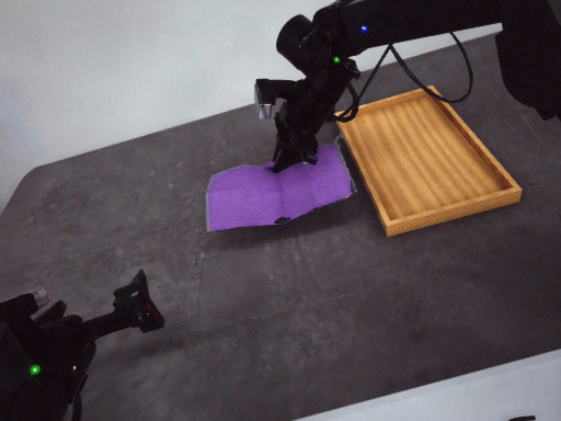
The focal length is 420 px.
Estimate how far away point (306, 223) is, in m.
0.687
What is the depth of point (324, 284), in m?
0.597
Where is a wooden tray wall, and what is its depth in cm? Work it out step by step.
Pixel: (468, 207)
Opposite edges: (392, 228), (521, 193)
Size in pixels = √((521 − 392)² + (228 − 193)²) = 134 px
Actual size ≈ 19.2 cm
Depth = focal length × actual size / size in pixels = 420 × 19.2 / 134 = 60.2 cm
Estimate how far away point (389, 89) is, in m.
0.897
